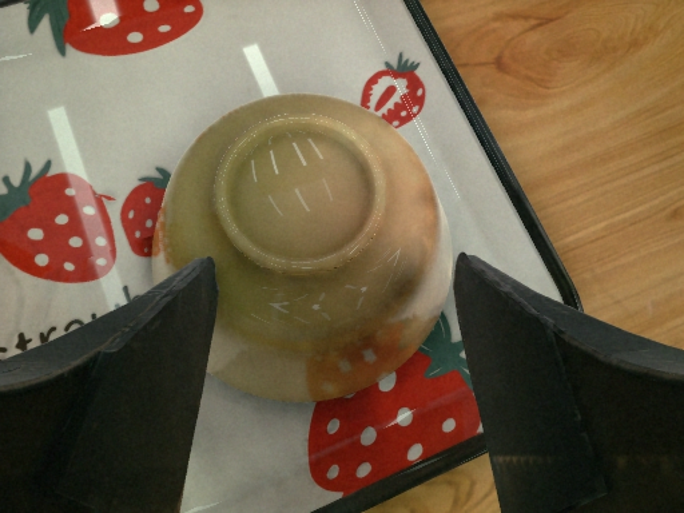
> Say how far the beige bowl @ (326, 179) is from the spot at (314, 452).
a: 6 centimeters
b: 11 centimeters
b
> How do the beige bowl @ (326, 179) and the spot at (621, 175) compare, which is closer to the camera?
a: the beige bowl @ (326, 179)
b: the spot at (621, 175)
a
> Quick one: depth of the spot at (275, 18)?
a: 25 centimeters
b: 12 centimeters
a
